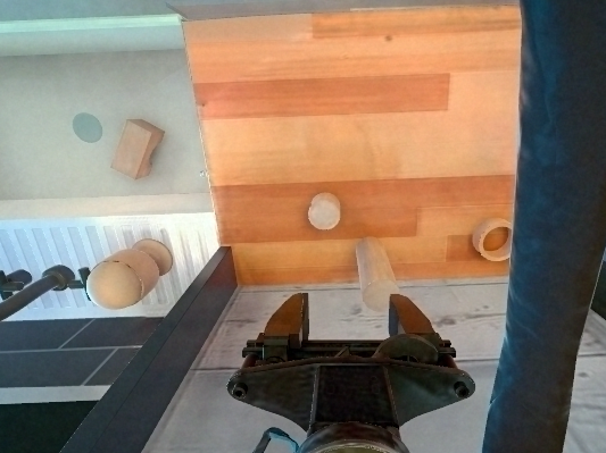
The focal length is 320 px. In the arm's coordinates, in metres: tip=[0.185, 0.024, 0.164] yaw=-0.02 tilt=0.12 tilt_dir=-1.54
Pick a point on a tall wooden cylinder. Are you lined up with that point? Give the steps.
Tall wooden cylinder: pixel (375, 291)
Going straight down, the gripper lands at: (343, 235)
Error right in the image ≈ 0.023 m
Error up in the image ≈ -0.012 m
Image right, in the arm's axes = (cos(yaw), sin(yaw)) = (cos(-0.02), sin(-0.02)) = (1.000, -0.020)
Image up, in the arm's axes = (-sin(yaw), cos(yaw)) = (0.020, 1.000)
Move = error right * image right + error up * image up = 0.023 * (1.000, -0.020) + (-0.012) * (0.020, 1.000) = (0.023, -0.012) m
Target = tip + move = (0.185, 0.024) + (0.023, -0.012) = (0.208, 0.012) m
Distance to move = sqrt(0.023^2 + (-0.012)^2) = 0.026 m
Lined up (within 0.02 m)? 0.026 >= 0.02, so no
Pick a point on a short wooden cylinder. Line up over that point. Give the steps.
Short wooden cylinder: pixel (326, 218)
Going straight down, the gripper lands at: (343, 235)
Error right in the image ≈ -0.016 m
Error up in the image ≈ 0.027 m
Image right, in the arm's axes = (cos(yaw), sin(yaw)) = (cos(-0.02), sin(-0.02)) = (1.000, -0.020)
Image up, in the arm's axes = (-sin(yaw), cos(yaw)) = (0.020, 1.000)
Move = error right * image right + error up * image up = -0.016 * (1.000, -0.020) + 0.027 * (0.020, 1.000) = (-0.015, 0.027) m
Target = tip + move = (0.185, 0.024) + (-0.015, 0.027) = (0.170, 0.051) m
Distance to move = sqrt((-0.015)^2 + 0.027^2) = 0.031 m
Lined up to begin with (within 0.02 m)? 0.031 >= 0.02, so no
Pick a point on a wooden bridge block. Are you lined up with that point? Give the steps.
Wooden bridge block: pixel (135, 142)
Going straight down, the gripper lands at: (343, 235)
Error right in the image ≈ -0.228 m
Error up in the image ≈ 0.087 m
Image right, in the arm's axes = (cos(yaw), sin(yaw)) = (cos(-0.02), sin(-0.02)) = (1.000, -0.020)
Image up, in the arm's axes = (-sin(yaw), cos(yaw)) = (0.020, 1.000)
Move = error right * image right + error up * image up = -0.228 * (1.000, -0.020) + 0.087 * (0.020, 1.000) = (-0.226, 0.092) m
Target = tip + move = (0.185, 0.024) + (-0.226, 0.092) = (-0.041, 0.116) m
Distance to move = sqrt((-0.226)^2 + 0.092^2) = 0.244 m
Lined up (within 0.02 m)? 0.244 >= 0.02, so no
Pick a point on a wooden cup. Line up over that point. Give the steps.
Wooden cup: pixel (158, 259)
Going straight down, the gripper lands at: (343, 235)
Error right in the image ≈ -0.184 m
Error up in the image ≈ -0.021 m
Image right, in the arm's axes = (cos(yaw), sin(yaw)) = (cos(-0.02), sin(-0.02)) = (1.000, -0.020)
Image up, in the arm's axes = (-sin(yaw), cos(yaw)) = (0.020, 1.000)
Move = error right * image right + error up * image up = -0.184 * (1.000, -0.020) + (-0.021) * (0.020, 1.000) = (-0.184, -0.017) m
Target = tip + move = (0.185, 0.024) + (-0.184, -0.017) = (0.001, 0.007) m
Distance to move = sqrt((-0.184)^2 + (-0.017)^2) = 0.185 m
Lined up to begin with (within 0.02 m)? 0.185 >= 0.02, so no
